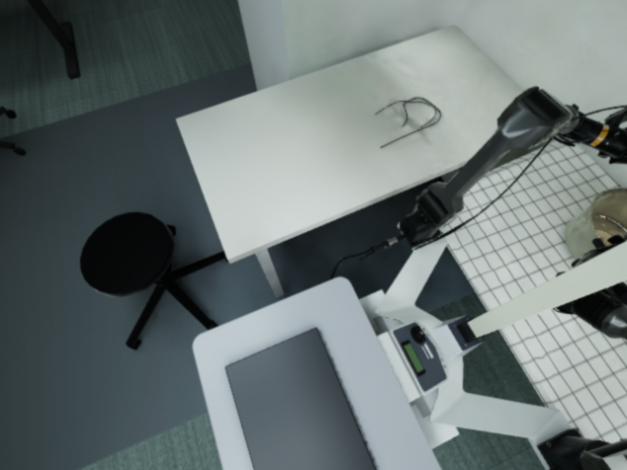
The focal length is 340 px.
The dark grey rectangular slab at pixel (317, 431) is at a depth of 712 mm.
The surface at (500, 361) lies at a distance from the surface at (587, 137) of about 1106 mm.
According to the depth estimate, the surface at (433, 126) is 1169 mm from the camera.
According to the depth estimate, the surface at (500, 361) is 1533 mm from the camera.
